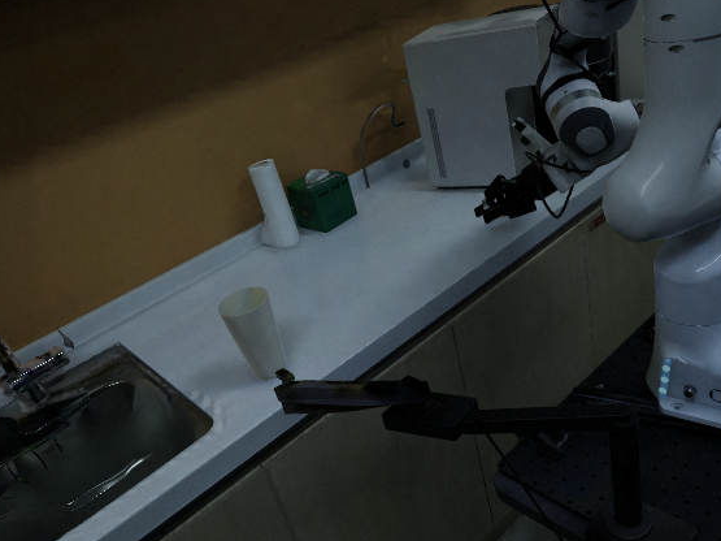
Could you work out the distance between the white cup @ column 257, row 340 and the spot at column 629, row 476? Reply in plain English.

About 0.60 meters, straight-line.

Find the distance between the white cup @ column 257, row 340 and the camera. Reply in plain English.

It's about 1.08 meters away.

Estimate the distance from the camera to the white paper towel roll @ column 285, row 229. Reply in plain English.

Its depth is about 1.58 meters.

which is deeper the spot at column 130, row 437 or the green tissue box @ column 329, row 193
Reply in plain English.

Probably the green tissue box @ column 329, row 193.

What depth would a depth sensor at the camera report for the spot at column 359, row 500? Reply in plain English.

That's 1.24 meters.

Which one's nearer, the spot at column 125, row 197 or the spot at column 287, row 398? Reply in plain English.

Should be the spot at column 287, row 398.

